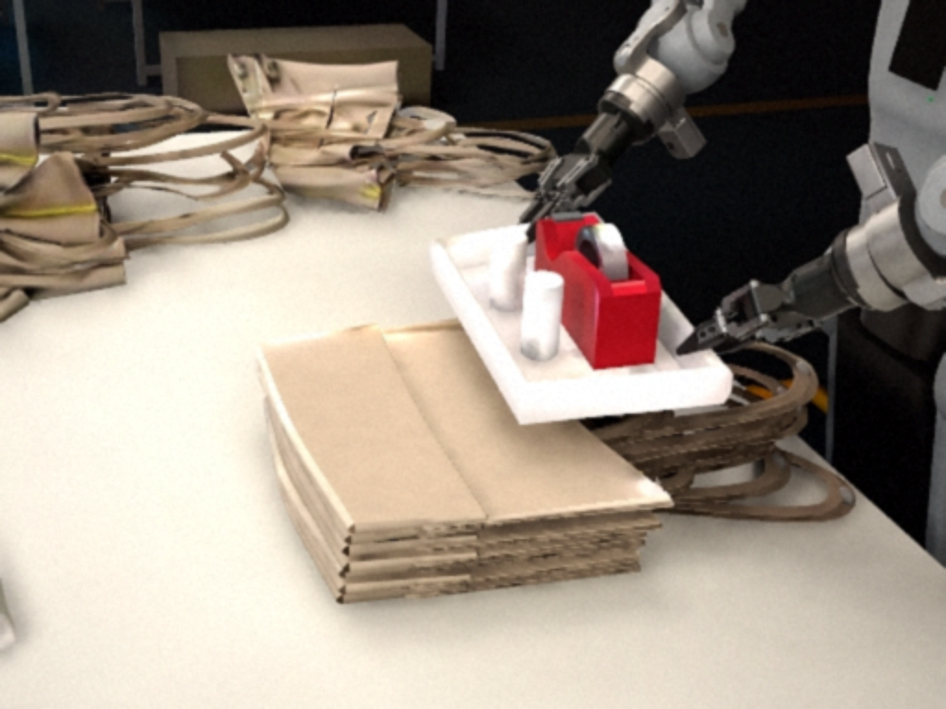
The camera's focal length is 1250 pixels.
how wide would u say the white cylinder @ (540, 301) is
Answer in mm.
Approx. 35 mm
Quick question, how long is the white cylinder @ (540, 301) (mm)?
Approx. 84 mm
